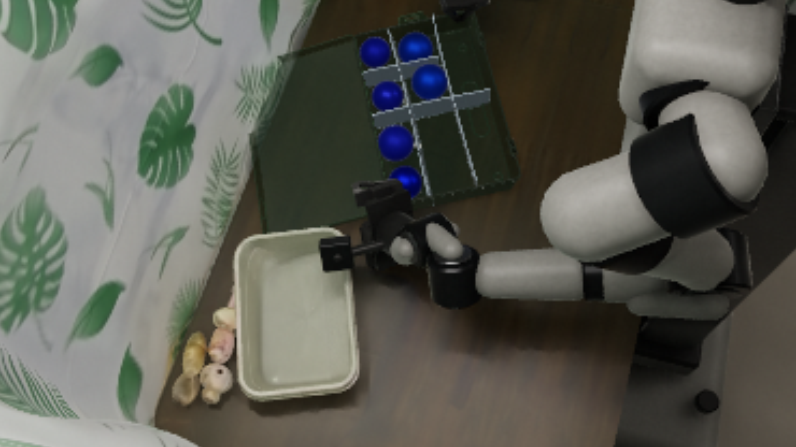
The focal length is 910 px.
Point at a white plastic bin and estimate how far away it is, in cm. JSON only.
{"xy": [269, 282], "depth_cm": 131.6}
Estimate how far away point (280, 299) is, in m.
1.303
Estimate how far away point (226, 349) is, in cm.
125.3
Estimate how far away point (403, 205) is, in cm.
121.9
